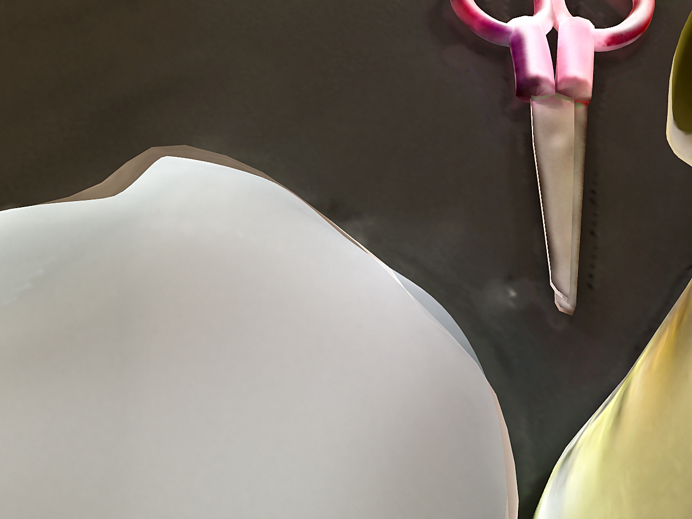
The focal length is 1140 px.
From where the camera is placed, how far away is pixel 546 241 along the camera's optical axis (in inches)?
10.74

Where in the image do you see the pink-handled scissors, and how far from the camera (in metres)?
(574, 71), 0.299 metres

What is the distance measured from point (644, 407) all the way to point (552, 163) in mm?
128

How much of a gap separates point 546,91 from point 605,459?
0.14 meters

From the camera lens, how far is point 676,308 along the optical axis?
164 millimetres

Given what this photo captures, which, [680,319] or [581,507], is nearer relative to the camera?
[680,319]

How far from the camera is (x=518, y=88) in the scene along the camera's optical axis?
11.71 inches

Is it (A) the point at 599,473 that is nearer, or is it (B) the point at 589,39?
(A) the point at 599,473

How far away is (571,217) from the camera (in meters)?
0.28

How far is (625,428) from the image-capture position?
173mm

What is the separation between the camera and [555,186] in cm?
28.1

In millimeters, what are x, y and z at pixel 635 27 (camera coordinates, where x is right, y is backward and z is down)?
(79, -311, -63)

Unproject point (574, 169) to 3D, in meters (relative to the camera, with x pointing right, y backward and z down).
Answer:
(0.057, -0.286, -0.023)

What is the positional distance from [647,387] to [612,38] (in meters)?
0.17

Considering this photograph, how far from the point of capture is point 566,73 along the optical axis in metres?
0.30

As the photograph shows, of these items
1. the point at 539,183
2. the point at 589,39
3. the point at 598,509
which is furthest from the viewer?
the point at 589,39

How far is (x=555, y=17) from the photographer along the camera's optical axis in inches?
12.34
